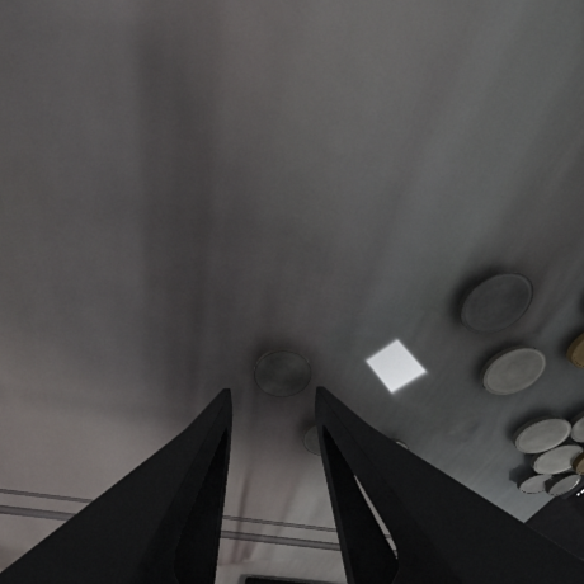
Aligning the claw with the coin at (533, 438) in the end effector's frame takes 132 mm to the right and 33 mm down.
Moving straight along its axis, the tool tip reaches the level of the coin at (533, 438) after 7 mm.
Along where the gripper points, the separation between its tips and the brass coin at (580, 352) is 7 mm.
